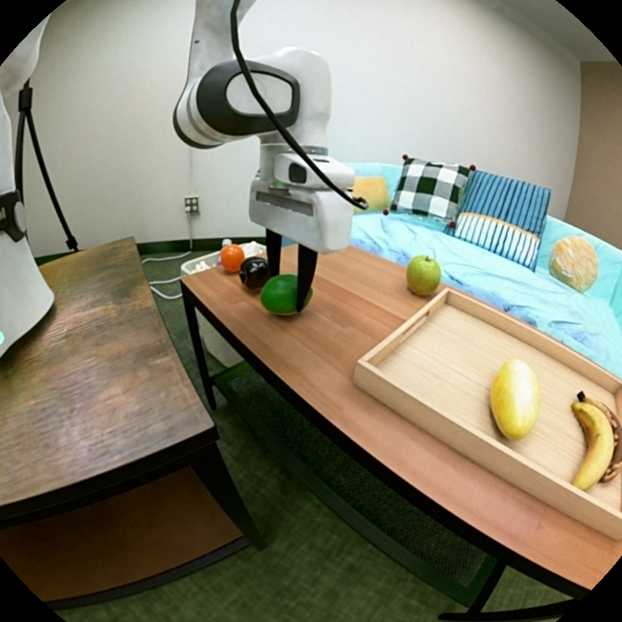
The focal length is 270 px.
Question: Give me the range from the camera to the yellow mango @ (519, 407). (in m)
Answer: 0.211 m.

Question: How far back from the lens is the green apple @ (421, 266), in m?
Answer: 0.487 m.

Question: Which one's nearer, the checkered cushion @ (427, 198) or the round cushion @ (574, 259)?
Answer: The round cushion.

